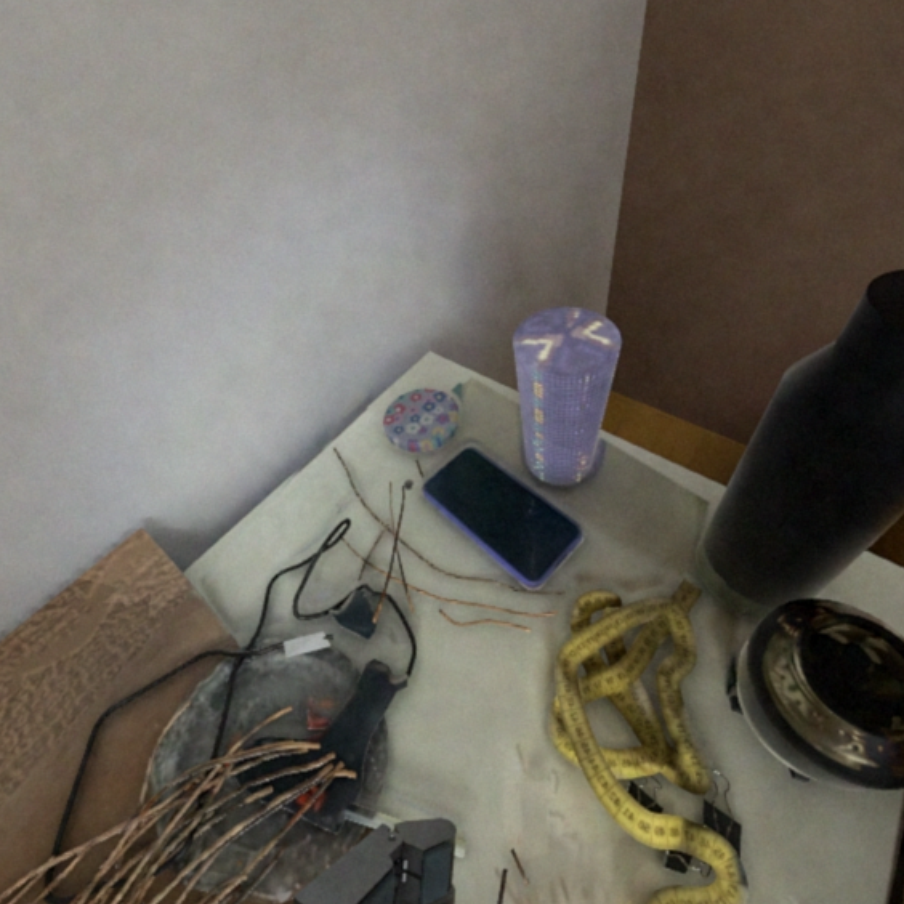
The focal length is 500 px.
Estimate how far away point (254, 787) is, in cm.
35.7
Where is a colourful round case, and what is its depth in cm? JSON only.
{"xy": [427, 422], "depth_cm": 59.0}
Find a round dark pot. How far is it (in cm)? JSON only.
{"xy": [794, 680], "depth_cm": 29.4}
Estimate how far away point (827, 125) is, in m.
0.803
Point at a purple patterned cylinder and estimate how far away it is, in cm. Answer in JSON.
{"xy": [560, 435], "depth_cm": 45.6}
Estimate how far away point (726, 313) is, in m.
1.111
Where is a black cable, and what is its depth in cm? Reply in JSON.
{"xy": [355, 619], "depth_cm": 43.9}
